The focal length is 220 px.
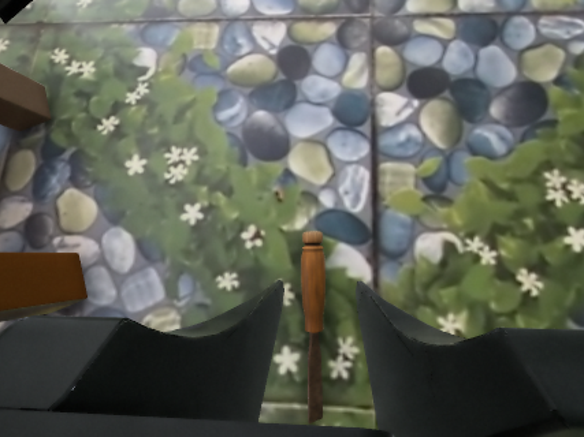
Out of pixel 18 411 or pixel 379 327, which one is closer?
pixel 18 411

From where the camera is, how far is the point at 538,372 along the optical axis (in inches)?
0.91

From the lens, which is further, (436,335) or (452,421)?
(436,335)

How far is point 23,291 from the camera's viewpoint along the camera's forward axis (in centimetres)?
19.6

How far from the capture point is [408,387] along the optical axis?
5.9 cm

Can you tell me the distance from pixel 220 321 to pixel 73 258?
0.235 meters

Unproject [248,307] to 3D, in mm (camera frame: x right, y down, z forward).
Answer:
(-16, 37, 96)

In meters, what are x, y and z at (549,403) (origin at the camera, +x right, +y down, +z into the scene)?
(0.029, 0.020, 0.021)

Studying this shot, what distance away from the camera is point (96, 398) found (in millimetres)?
34

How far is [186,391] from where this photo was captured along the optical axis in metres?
0.053

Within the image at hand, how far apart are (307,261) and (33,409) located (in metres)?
0.162

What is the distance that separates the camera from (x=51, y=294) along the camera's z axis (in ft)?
0.689

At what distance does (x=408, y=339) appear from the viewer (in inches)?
2.28

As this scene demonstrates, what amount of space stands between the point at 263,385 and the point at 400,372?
71 millimetres

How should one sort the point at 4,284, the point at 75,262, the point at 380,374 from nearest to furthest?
the point at 380,374
the point at 4,284
the point at 75,262

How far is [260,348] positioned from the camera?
102 millimetres

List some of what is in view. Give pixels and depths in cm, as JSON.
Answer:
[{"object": "chisel", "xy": [308, 279], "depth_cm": 18.3}]

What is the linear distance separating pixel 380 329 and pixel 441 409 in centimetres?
4.2
